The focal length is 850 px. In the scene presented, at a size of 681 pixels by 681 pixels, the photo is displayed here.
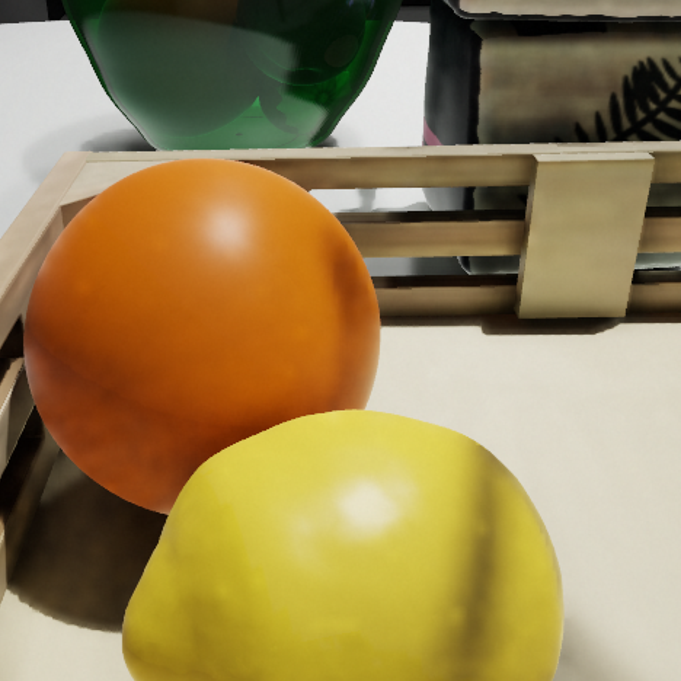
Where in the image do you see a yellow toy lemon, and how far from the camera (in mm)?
(393,574), 103 mm

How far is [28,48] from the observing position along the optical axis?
59.4cm

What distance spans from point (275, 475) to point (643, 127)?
0.19 meters

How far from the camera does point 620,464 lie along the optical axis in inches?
7.63

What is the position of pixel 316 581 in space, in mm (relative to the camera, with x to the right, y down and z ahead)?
(-3, 28, 101)

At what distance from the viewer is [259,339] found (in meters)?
0.14

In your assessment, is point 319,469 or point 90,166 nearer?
point 319,469

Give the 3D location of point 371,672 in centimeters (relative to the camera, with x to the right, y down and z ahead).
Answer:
(0.3, 3.8, 10.0)

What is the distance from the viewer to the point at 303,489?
0.11 m

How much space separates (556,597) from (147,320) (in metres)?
0.07

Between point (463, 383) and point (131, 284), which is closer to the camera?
point (131, 284)

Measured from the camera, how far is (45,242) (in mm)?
184

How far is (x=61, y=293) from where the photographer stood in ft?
0.47

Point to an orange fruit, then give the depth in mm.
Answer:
(168,371), 135 mm

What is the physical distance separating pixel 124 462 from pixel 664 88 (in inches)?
7.46

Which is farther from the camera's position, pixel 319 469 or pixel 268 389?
pixel 268 389

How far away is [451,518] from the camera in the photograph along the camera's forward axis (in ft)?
0.36

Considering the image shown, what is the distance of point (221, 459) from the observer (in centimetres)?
11.8
